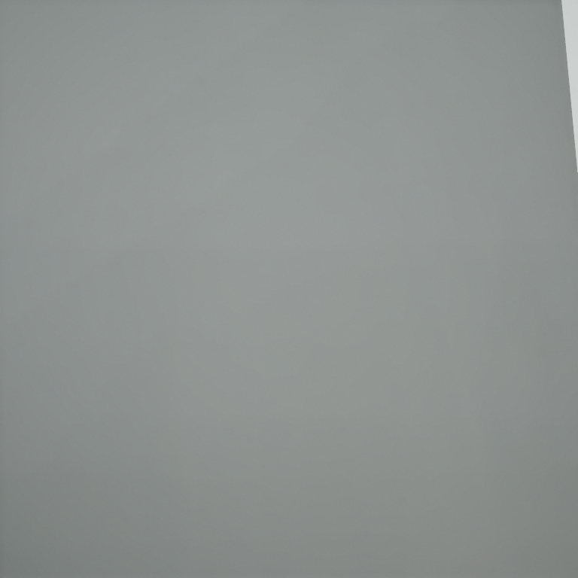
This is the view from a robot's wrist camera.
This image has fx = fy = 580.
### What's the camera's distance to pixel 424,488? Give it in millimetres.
About 37 millimeters

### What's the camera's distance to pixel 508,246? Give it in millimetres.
About 40 millimeters

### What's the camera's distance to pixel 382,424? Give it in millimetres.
About 37 millimeters

